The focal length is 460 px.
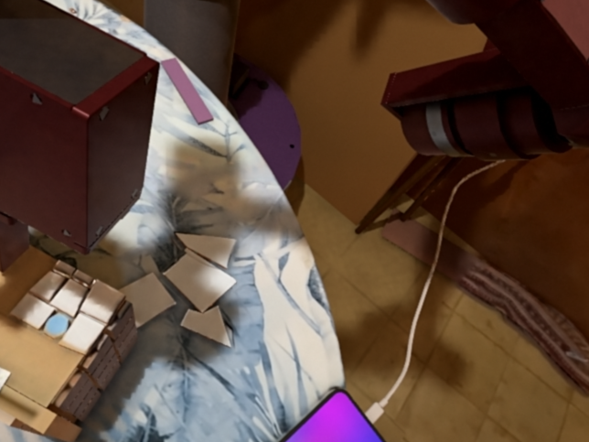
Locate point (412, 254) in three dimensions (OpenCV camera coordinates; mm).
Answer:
(354, 99, 1398)

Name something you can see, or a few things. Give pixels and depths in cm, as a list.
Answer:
- purple rectangular block (172, 66): 55.0 cm
- white tile (210, 320): 42.4 cm

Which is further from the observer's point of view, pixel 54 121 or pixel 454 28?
pixel 454 28

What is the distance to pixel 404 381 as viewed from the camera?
121.5 centimetres

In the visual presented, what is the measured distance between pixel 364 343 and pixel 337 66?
70.9cm

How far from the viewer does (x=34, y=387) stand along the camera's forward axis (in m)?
0.280

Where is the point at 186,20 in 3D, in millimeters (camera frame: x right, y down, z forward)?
(-170, -315, 702)

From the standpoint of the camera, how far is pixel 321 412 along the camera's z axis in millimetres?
407

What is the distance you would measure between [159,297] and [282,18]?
84.3 centimetres

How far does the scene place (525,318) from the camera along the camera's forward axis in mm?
1370

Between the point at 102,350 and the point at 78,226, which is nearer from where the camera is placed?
the point at 78,226

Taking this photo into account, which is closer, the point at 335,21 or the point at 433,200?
the point at 335,21

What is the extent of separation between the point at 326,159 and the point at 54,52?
1.146 meters

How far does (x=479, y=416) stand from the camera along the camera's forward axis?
4.009 feet

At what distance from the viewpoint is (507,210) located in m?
1.287

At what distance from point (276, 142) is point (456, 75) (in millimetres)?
797

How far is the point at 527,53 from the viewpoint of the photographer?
231mm

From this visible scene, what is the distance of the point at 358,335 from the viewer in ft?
4.070
